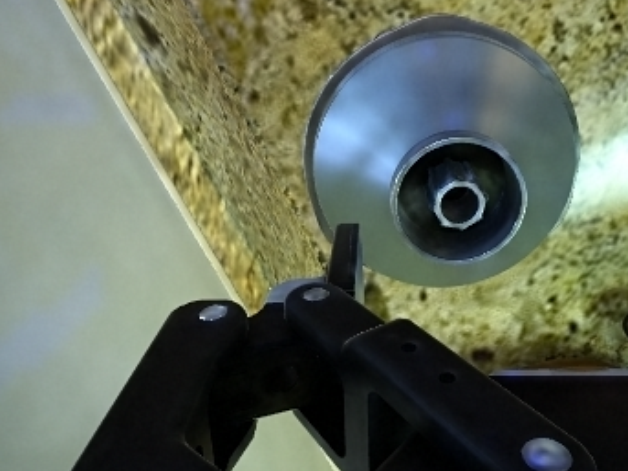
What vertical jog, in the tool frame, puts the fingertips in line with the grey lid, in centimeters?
up by 0.6
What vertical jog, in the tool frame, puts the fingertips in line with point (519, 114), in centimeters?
up by 1.6
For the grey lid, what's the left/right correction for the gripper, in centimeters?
left by 2.6
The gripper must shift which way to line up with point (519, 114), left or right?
right
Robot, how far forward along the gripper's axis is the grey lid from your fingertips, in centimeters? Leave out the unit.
8.0
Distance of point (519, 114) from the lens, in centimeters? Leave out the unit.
25.8
